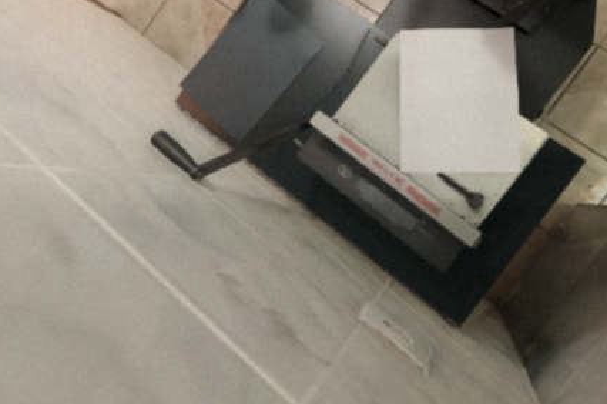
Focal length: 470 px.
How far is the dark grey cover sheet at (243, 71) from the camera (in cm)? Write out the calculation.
Real span ≈ 30.0 cm
Edges: (208, 113), (292, 14)
Span in pixels = sqrt((292 - 208)^2 + (113 - 14)^2) = 130 px
Depth = focal length * real span / span in pixels = 470 * 30.0 / 130 = 108.5 cm
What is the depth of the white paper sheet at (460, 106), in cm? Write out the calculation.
Real span ≈ 27.7 cm
Edges: (460, 28), (460, 172)
Span in pixels = 172 - 28 = 144 px
Depth = focal length * real span / span in pixels = 470 * 27.7 / 144 = 90.4 cm
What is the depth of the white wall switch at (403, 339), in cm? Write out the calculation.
Real span ≈ 11.7 cm
Edges: (364, 305), (428, 360)
Span in pixels = sqrt((428 - 364)^2 + (360 - 305)^2) = 84 px
Depth = focal length * real span / span in pixels = 470 * 11.7 / 84 = 65.5 cm
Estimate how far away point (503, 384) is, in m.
0.831
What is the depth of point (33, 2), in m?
1.172
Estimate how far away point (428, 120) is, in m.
0.890
